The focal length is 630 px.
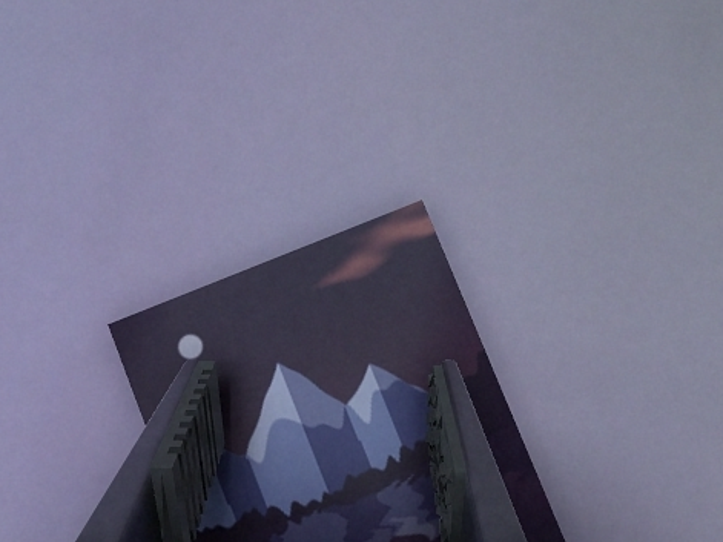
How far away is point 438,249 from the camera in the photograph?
0.171m

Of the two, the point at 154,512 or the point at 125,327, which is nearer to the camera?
the point at 154,512

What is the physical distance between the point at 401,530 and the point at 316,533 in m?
0.022

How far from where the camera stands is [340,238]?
17.1 centimetres

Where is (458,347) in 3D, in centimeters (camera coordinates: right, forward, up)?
(2.6, 16.7, -2.0)

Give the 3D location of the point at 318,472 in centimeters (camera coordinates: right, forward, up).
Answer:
(-1.1, 16.2, -5.2)

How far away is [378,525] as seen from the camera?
16.0cm

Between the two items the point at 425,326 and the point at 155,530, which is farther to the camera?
the point at 425,326

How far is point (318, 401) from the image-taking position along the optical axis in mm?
165

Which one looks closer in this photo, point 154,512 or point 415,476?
point 154,512

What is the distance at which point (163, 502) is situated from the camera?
0.113 m

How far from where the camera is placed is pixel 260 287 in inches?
6.63

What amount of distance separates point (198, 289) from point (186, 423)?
0.051 metres

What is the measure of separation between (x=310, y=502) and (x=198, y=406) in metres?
0.047

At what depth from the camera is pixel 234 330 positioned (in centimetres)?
16.7

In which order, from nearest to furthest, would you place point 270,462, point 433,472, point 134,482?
point 134,482, point 433,472, point 270,462

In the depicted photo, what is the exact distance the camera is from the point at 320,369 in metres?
0.166

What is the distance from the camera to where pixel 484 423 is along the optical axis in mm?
164

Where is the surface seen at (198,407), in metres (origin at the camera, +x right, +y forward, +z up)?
(-0.034, 0.133, -0.029)

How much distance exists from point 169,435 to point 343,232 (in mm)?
73

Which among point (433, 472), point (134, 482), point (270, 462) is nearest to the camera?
point (134, 482)

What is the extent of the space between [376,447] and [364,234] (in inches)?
2.22
